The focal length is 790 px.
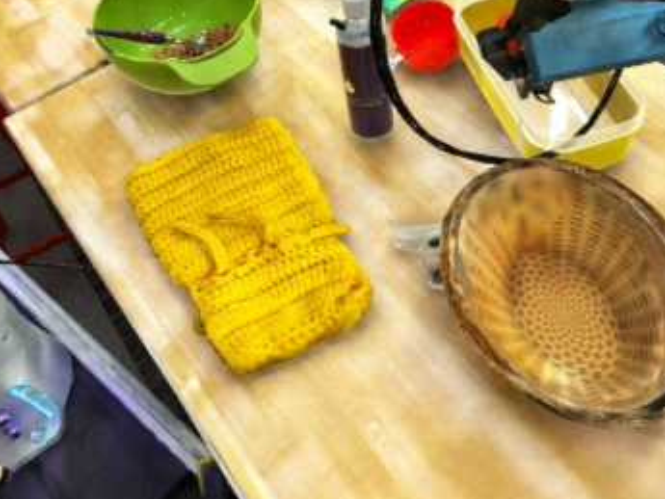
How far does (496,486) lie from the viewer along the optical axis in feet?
1.962

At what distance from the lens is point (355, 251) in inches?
28.94

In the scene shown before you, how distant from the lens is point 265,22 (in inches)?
37.42

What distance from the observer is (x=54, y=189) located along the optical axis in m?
0.831

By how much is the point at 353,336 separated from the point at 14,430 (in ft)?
1.260

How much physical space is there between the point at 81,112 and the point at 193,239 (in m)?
0.267

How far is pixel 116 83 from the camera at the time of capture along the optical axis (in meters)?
0.919

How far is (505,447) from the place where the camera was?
0.613 m

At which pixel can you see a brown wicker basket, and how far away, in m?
(617, 359), 0.620 m

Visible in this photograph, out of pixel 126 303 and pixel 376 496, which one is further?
pixel 126 303

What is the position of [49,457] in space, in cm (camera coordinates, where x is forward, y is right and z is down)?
(85.2, -29.5, 21.5)

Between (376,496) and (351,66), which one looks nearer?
(376,496)

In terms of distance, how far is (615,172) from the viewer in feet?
2.454

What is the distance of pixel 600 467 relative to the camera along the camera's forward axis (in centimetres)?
59.6

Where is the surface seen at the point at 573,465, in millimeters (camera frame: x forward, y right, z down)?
(599, 178, 158)

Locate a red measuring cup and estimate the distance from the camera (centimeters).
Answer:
(419,27), 88.5 centimeters

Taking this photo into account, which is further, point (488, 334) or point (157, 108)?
point (157, 108)

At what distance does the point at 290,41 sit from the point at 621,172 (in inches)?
16.12

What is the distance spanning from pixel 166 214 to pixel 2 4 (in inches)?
19.36

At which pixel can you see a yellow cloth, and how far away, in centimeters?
[209, 199], 77.3 centimeters
